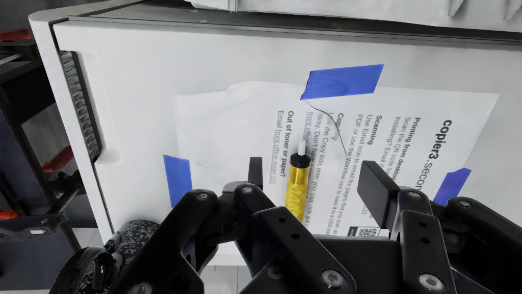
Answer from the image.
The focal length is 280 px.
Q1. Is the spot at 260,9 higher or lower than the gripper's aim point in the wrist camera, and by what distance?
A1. Up: 91 mm

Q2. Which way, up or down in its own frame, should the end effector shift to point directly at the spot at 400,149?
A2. Down

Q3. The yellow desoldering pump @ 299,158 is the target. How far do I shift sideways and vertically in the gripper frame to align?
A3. Right: 6 mm / down: 25 mm

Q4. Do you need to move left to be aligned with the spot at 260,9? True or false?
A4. True

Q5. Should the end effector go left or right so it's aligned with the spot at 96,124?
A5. Left

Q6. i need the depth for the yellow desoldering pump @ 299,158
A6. 252 mm

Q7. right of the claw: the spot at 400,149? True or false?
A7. True

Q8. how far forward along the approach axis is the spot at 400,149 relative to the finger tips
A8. 94 mm

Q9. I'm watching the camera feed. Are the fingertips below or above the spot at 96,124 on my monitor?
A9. Below

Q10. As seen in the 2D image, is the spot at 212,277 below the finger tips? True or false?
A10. True

